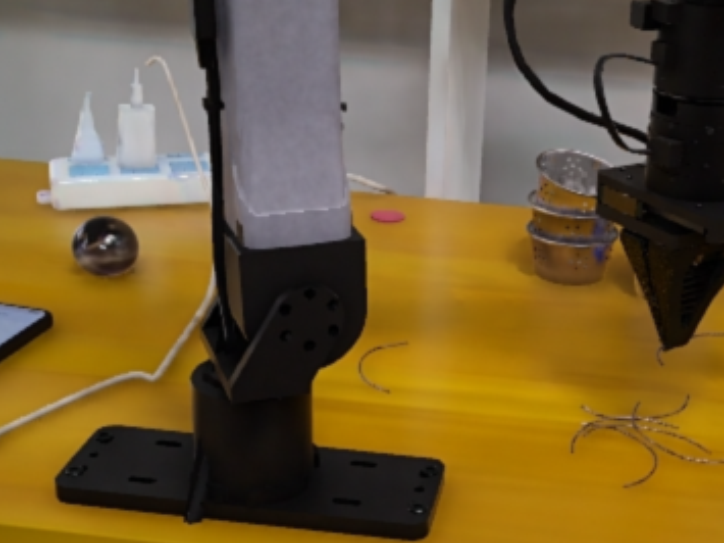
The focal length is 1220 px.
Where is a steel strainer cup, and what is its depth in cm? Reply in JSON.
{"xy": [553, 229], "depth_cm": 94.5}
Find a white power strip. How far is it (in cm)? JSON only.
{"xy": [113, 186], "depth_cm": 105.8}
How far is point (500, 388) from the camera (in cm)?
79.1
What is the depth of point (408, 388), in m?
0.783
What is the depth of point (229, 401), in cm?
60.6
